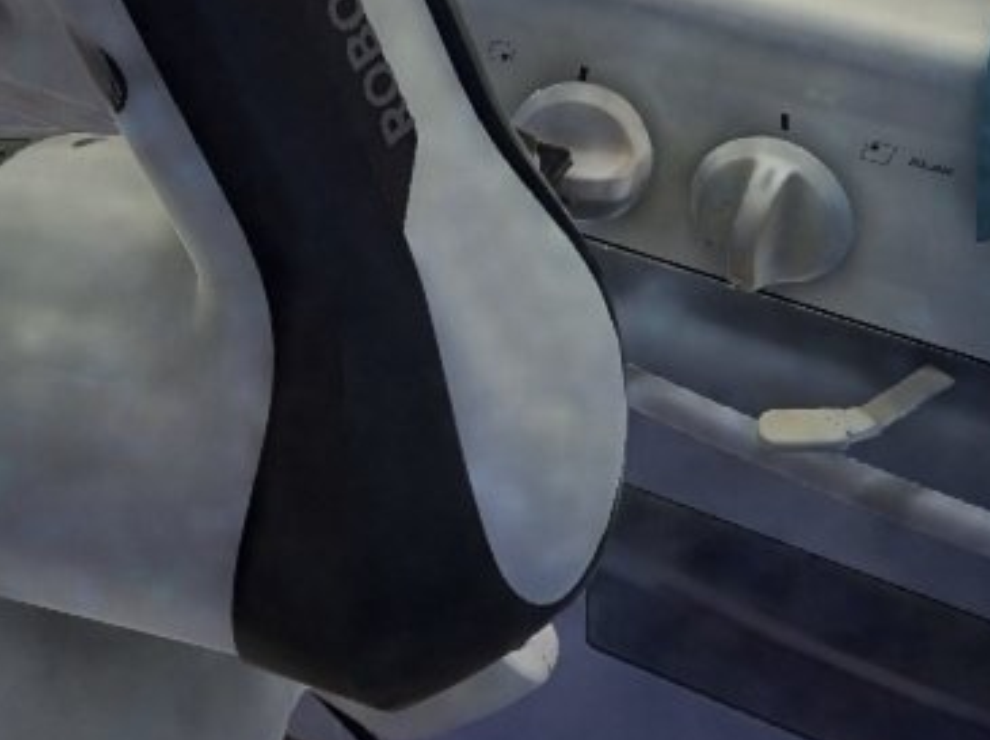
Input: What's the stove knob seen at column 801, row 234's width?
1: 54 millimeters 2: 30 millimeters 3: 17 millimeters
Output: 1: 54 millimeters
